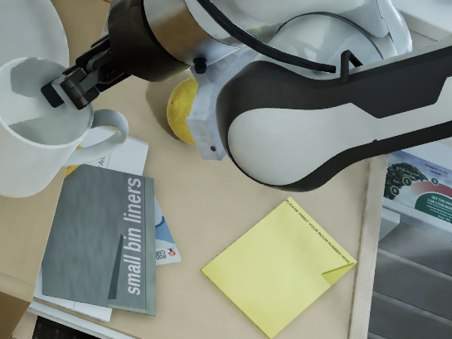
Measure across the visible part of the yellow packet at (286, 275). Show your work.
Physical size: about 9.3 cm
Opposite edges: (247, 231), (311, 303)
Size in the image = sqrt((311 - 247)^2 + (303 - 231)^2) = 96 px
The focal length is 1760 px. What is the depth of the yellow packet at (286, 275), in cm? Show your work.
Distance from the camera = focal length * physical size / size in the image = 1760 * 9.3 / 96 = 170.5 cm
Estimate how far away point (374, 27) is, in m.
1.274
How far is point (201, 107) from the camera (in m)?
1.361
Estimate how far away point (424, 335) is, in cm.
207.4
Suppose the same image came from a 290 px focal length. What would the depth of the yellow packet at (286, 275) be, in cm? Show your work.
Distance from the camera = focal length * physical size / size in the image = 290 * 9.3 / 96 = 28.1 cm
